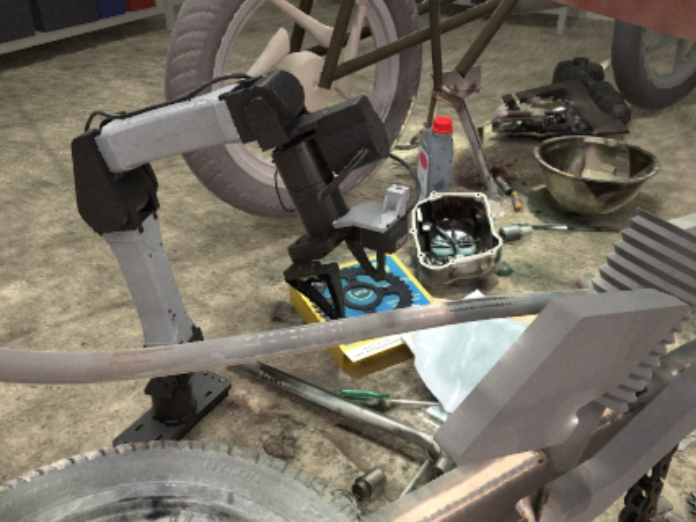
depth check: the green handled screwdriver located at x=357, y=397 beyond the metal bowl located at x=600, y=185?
No.

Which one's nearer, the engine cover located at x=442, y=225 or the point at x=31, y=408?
The point at x=31, y=408.

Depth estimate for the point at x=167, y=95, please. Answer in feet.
~4.2 feet.

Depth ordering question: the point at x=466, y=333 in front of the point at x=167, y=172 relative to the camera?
Yes.

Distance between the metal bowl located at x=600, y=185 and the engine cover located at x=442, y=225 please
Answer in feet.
~1.2 feet.

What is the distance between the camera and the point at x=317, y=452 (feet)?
~3.3 feet.

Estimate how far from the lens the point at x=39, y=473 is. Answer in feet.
~2.6 feet.

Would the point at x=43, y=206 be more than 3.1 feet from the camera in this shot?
Yes.

